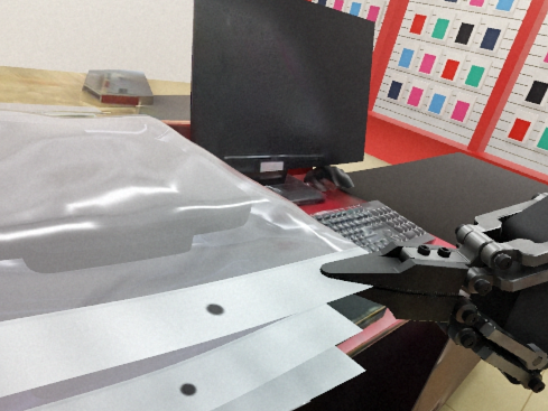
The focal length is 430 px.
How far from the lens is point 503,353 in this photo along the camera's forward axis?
0.202 metres

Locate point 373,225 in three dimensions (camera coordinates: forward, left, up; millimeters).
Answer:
(868, -201, -40)

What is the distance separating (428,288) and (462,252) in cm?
2.6

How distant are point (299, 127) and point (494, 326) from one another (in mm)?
762

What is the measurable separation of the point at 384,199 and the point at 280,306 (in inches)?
43.55

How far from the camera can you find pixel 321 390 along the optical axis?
19.7 cm

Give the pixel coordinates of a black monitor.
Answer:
(265, 59)

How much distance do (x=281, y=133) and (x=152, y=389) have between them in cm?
75.5

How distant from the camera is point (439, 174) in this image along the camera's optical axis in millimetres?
1612

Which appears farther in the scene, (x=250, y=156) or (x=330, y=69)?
(x=330, y=69)

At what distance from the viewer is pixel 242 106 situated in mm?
786

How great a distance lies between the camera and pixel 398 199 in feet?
4.065

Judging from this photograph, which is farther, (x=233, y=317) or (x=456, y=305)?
(x=456, y=305)

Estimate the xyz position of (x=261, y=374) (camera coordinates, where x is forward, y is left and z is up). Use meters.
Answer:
(0.173, 0.005, -0.068)

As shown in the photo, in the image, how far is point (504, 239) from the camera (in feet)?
0.653

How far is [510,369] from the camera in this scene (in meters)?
0.198

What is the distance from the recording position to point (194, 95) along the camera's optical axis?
0.707m

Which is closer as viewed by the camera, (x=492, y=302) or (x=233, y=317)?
(x=233, y=317)
